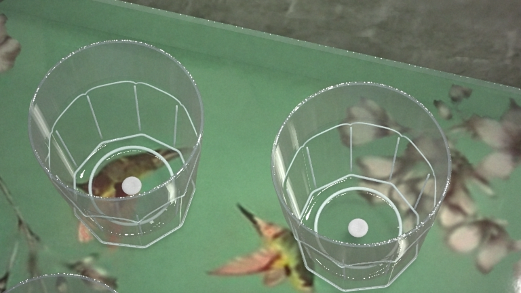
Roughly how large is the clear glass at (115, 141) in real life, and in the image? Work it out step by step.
Real size ≈ 8.2 cm
Opposite edges: (27, 131), (200, 151)
Apparent size = √((200 - 27)² + (151 - 131)²) = 174 px
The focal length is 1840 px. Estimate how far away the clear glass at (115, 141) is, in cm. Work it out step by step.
Distance from the camera = focal length · real size / apparent size = 1840 · 8.2 / 174 = 86.7 cm
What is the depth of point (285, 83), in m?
0.964
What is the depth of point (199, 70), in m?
0.969
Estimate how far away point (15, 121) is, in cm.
96.0
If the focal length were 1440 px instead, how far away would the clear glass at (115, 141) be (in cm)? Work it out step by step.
Distance from the camera = focal length · real size / apparent size = 1440 · 8.2 / 174 = 67.9 cm
